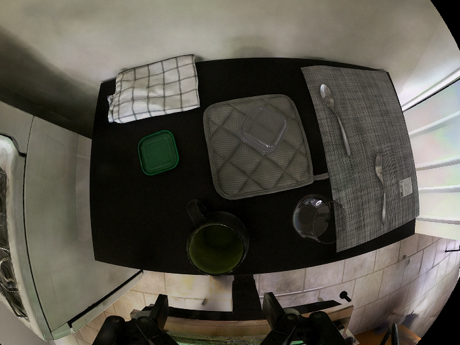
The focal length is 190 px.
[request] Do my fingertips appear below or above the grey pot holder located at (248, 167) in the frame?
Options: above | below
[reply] below
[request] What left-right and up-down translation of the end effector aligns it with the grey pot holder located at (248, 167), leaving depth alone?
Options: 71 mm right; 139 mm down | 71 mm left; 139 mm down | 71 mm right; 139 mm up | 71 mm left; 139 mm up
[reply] 71 mm right; 139 mm up
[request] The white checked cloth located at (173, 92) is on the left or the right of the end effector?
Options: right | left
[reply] left
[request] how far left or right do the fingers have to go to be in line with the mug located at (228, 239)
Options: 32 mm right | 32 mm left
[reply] 32 mm right
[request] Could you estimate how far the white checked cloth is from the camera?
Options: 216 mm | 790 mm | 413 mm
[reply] 413 mm
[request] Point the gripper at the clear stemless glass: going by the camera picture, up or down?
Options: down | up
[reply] up
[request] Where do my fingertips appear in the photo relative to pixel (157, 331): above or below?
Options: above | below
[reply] above
